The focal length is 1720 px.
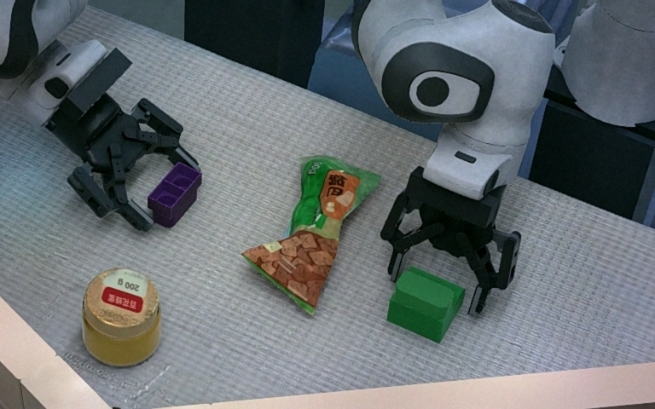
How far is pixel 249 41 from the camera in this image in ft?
7.37

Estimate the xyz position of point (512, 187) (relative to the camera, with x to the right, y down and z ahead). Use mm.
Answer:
(213, -20, 1978)

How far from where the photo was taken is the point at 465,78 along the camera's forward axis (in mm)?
1671

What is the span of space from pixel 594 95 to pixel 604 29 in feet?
0.30

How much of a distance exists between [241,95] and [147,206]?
203 mm

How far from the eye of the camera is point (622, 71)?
200.5cm

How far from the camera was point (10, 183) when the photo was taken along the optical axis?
6.347ft

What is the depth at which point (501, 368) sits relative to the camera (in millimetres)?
1816

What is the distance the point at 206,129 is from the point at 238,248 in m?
0.18

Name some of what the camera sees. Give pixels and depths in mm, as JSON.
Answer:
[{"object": "yellow jar", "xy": [105, 348], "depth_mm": 1755}, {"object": "purple brick", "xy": [171, 193], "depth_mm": 1910}]

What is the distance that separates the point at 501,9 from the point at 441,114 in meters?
0.12

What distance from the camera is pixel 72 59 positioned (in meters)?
1.82

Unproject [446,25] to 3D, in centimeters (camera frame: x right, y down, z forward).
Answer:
(11.7, -17.7, 169.0)

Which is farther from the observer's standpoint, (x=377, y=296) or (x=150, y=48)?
(x=150, y=48)

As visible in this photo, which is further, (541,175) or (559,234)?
(541,175)

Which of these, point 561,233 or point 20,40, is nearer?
point 20,40

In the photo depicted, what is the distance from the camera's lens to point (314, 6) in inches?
90.54

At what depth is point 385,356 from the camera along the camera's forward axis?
181.5 cm
